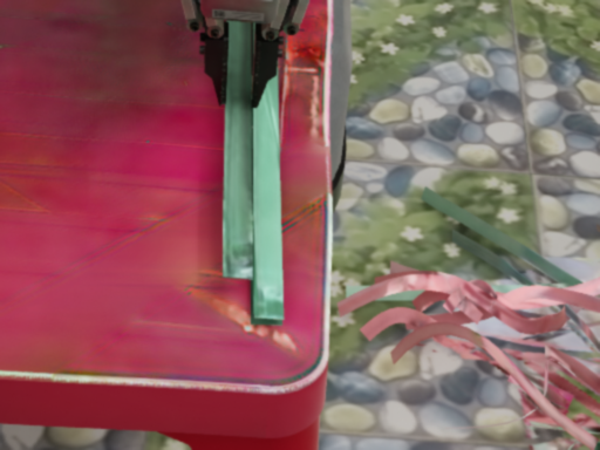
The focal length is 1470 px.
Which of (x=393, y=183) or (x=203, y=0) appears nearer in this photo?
(x=203, y=0)

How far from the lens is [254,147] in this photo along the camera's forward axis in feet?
3.08

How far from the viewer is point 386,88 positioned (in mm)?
1799

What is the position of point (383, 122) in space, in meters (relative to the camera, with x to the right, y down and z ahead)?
(0.100, -0.122, 1.752)

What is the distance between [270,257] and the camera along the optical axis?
872 millimetres

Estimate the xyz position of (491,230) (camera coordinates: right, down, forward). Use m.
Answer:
(0.207, 0.006, 1.590)

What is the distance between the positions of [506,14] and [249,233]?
1.15 meters

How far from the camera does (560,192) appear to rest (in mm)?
1682

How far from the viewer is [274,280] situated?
859mm

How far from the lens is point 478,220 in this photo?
1.60m

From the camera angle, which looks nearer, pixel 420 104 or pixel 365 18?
pixel 420 104

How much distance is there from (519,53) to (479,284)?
0.52m

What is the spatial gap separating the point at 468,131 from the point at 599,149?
0.513 ft

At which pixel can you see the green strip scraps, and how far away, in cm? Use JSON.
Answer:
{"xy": [435, 198], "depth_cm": 164.3}

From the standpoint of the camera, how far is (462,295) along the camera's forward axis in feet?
4.73

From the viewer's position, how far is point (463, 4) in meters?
1.94

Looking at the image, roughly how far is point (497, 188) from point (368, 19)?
1.123 ft

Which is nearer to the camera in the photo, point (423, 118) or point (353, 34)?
point (423, 118)
